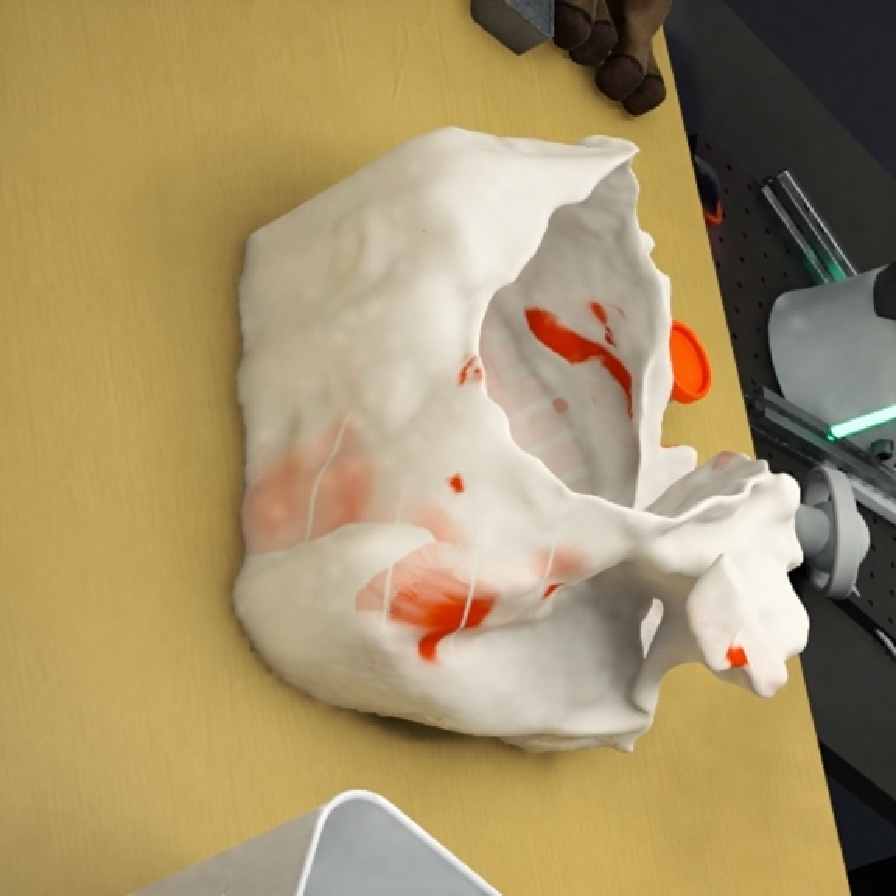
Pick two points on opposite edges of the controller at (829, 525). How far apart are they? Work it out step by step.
True size ~ 9.2 cm
Opposite edges: (813, 468), (849, 594)
Size in the image = sqrt((849 - 813)**2 + (594 - 468)**2) = 131 px
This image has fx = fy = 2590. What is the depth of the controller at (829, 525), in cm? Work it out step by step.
Distance = focal length * true size / size in the image = 2590 * 9.2 / 131 = 181.9 cm
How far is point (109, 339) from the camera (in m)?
1.230
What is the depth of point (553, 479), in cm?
121.7
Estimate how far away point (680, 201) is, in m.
1.736
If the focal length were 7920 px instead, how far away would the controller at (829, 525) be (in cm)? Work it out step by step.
Distance = focal length * true size / size in the image = 7920 * 9.2 / 131 = 556.2 cm
